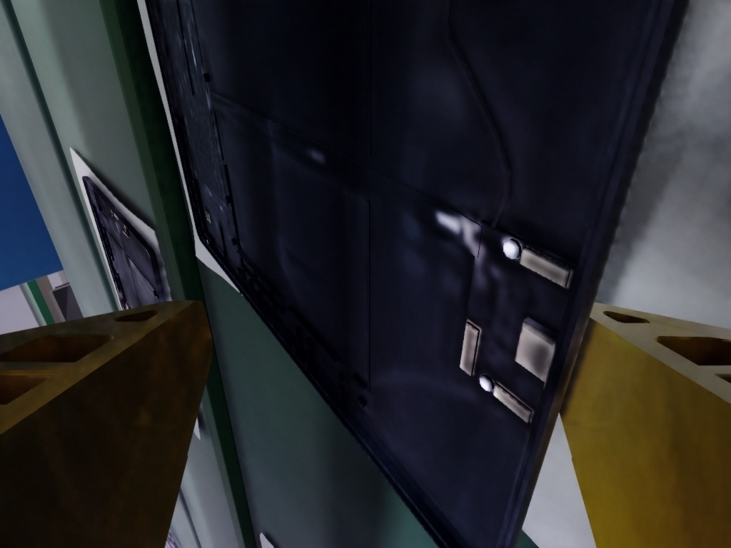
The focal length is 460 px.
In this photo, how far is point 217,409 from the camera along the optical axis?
40.5 centimetres

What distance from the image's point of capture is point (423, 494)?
0.133 metres

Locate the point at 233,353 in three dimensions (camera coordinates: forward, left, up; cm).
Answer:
(34.1, 9.8, -5.9)

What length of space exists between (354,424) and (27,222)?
3.776 ft

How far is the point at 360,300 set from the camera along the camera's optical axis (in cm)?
13.0

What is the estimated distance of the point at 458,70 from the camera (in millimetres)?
75

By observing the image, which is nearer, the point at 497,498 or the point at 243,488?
the point at 497,498

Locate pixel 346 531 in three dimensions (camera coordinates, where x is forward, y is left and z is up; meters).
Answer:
(0.306, 0.013, -0.172)

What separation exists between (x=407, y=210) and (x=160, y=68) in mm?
192

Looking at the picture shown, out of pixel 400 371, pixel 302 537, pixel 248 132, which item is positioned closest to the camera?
pixel 400 371

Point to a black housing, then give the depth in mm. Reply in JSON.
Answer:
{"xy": [131, 282], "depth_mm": 496}

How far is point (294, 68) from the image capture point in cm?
12.2

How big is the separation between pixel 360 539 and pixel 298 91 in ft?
0.908

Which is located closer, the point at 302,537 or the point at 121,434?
the point at 121,434

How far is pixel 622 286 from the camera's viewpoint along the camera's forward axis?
10.5 centimetres

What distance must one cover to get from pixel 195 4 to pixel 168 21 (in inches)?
1.84

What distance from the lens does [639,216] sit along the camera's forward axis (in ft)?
0.318

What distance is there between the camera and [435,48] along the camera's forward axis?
0.255 feet
